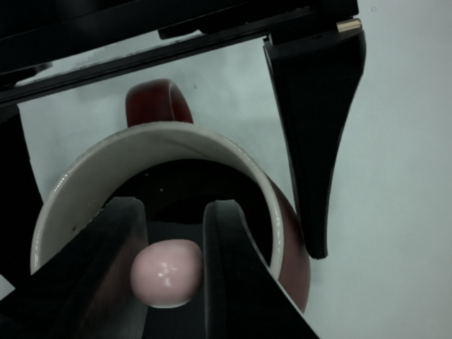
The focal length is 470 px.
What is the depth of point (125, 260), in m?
0.08
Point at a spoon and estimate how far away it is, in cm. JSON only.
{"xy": [171, 284], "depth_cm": 7.2}
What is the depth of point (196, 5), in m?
0.11
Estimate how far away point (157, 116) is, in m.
0.17
